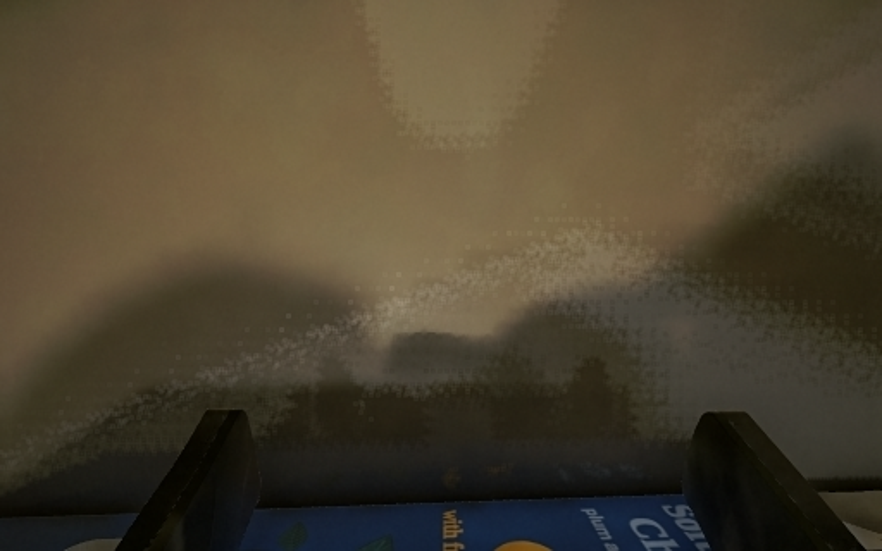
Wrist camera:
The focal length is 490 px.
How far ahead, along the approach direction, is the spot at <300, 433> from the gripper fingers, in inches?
0.6 in
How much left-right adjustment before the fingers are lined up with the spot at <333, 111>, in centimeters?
left: 3.7 cm
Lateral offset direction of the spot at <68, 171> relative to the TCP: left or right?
left
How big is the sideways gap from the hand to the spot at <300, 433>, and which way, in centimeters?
left: 4.5 cm
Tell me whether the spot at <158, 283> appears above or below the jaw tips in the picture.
above
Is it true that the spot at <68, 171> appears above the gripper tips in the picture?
yes
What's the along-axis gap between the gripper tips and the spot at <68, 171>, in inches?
1.9 in
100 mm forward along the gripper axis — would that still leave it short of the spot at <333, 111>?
no
